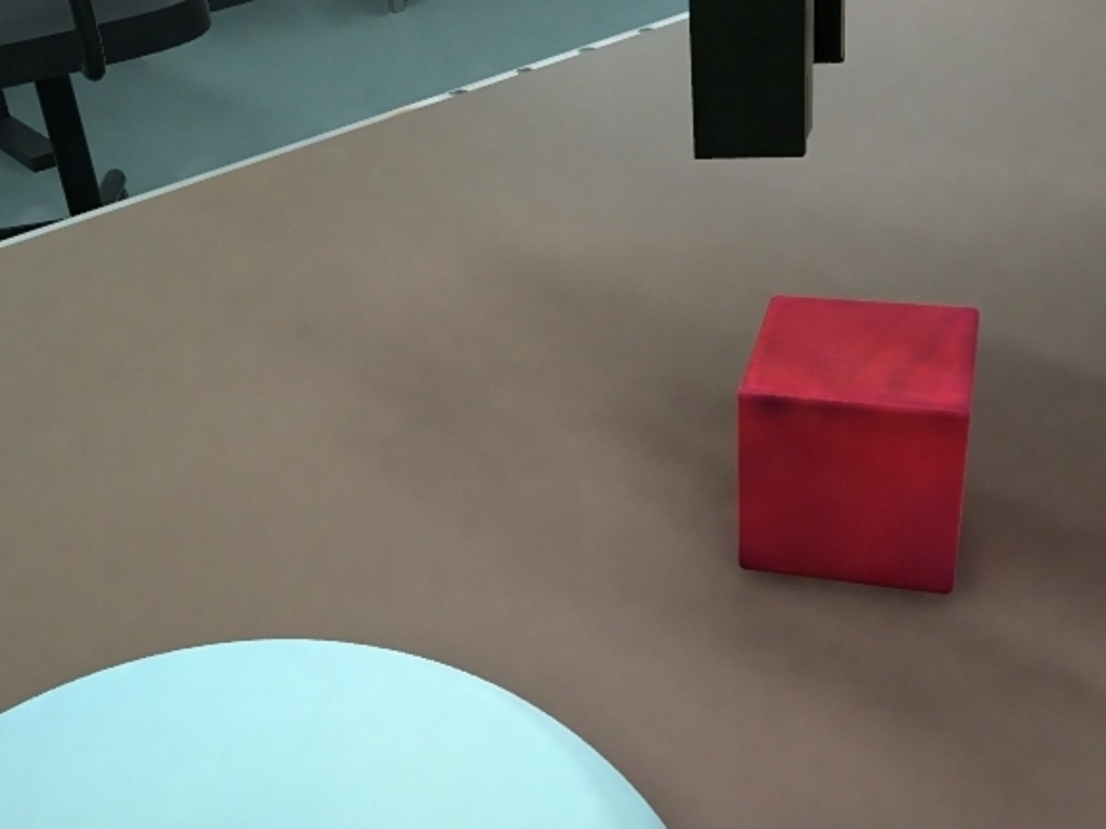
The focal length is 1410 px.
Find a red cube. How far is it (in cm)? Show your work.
Location: (857, 507)
Opposite edges: (837, 581), (864, 301)
Size in the image = √((864 - 837)² + (581 - 301)²) = 281 px
True size ≈ 6.8 cm
Depth = focal length · true size / size in the image = 1410 · 6.8 / 281 = 34.1 cm
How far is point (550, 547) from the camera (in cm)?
35.4
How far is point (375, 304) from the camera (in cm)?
48.1
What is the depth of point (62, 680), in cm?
32.9
